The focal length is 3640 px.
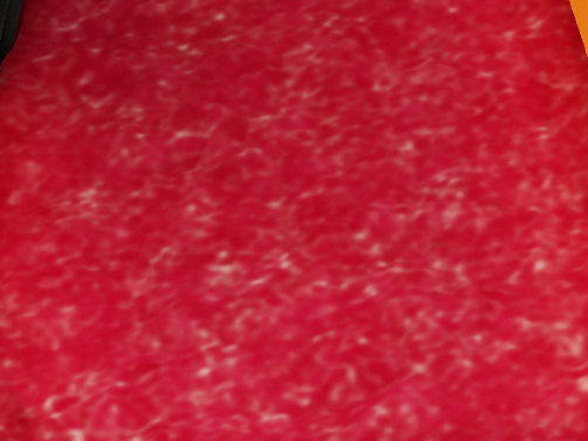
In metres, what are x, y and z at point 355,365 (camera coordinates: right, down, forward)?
(0.005, 0.013, 0.313)

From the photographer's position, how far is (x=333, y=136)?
0.337m

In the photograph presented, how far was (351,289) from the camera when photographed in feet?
1.053

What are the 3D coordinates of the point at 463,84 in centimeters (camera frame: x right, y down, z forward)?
(1.6, -1.3, 33.9)

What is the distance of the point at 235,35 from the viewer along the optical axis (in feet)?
1.152

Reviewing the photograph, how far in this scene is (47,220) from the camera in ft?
1.096

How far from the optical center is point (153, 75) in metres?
0.348

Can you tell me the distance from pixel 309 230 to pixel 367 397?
0.022 metres

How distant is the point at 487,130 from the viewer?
334 millimetres

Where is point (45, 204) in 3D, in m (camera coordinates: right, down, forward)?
(-0.023, -0.002, 0.337)

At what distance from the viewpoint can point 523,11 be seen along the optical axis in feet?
1.136

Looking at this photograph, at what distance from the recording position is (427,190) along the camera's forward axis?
12.97 inches

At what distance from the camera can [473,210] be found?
12.82 inches
